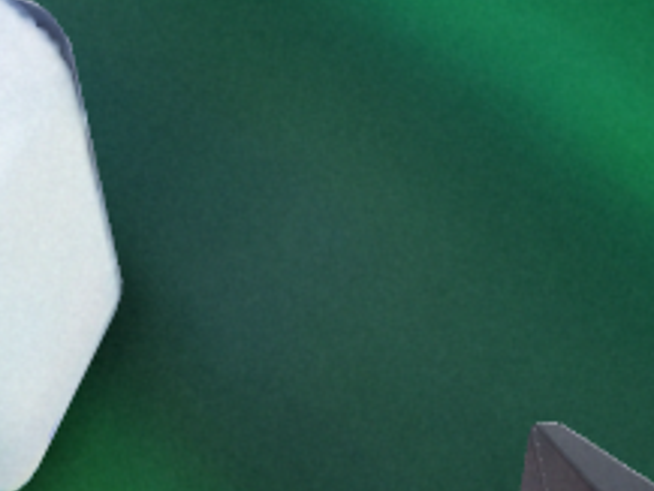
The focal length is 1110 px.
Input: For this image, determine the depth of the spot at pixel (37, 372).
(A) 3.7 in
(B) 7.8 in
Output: (B) 7.8 in
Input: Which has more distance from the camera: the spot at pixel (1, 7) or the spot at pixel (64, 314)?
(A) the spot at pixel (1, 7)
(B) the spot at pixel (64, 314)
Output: (B) the spot at pixel (64, 314)
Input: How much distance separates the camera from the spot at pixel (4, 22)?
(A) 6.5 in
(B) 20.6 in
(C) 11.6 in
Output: (A) 6.5 in
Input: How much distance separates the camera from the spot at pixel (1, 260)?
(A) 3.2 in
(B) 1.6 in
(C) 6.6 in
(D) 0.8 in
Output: (C) 6.6 in
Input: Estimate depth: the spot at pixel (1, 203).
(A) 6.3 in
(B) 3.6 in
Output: (A) 6.3 in
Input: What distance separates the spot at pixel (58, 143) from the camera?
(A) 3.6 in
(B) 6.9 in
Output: (B) 6.9 in
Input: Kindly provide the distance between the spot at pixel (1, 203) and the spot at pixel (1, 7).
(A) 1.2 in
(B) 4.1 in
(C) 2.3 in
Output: (A) 1.2 in
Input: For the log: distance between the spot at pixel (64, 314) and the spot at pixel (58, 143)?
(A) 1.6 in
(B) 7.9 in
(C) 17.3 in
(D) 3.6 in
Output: (A) 1.6 in
